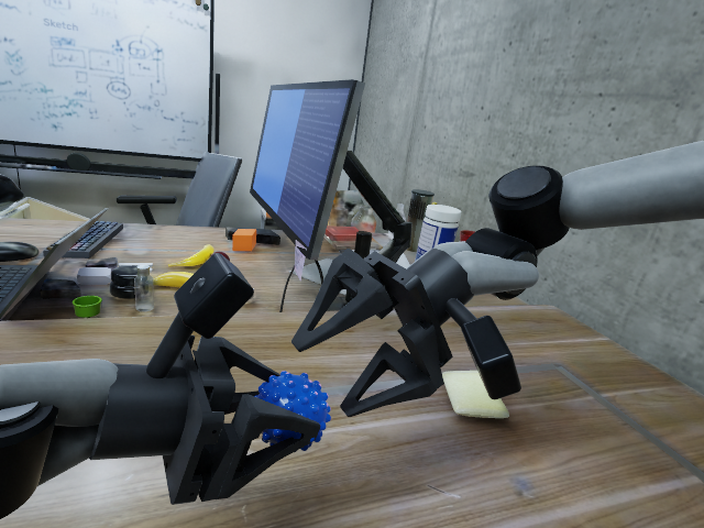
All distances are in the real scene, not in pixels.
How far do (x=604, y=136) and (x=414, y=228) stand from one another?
0.644 meters

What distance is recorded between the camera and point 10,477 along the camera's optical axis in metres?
0.194

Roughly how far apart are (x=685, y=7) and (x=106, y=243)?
57.67 inches

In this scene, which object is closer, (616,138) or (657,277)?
(657,277)

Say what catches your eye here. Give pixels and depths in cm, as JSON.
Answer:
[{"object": "small clear bottle", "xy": [144, 300], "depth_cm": 84.7}, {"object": "laptop", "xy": [11, 285], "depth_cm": 84.8}, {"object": "black computer mouse", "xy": [17, 249], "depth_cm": 100.3}]

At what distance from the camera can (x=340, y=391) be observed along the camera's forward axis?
63.7 centimetres

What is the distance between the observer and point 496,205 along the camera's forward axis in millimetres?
381

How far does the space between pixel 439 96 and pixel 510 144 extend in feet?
1.694

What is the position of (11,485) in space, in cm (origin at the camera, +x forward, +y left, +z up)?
(19.6, 16.0, -10.4)

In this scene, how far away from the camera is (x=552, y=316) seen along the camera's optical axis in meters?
1.020

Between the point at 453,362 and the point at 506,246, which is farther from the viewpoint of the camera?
the point at 453,362

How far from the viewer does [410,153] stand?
188.4cm

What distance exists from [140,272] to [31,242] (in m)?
0.537

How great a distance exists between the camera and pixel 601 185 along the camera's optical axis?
34.4cm

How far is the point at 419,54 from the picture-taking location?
182.1 centimetres

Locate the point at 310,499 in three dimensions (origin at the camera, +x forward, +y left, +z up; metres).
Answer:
(0.453, 0.045, -0.256)

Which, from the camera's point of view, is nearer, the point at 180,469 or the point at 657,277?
the point at 180,469

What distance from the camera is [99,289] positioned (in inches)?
36.31
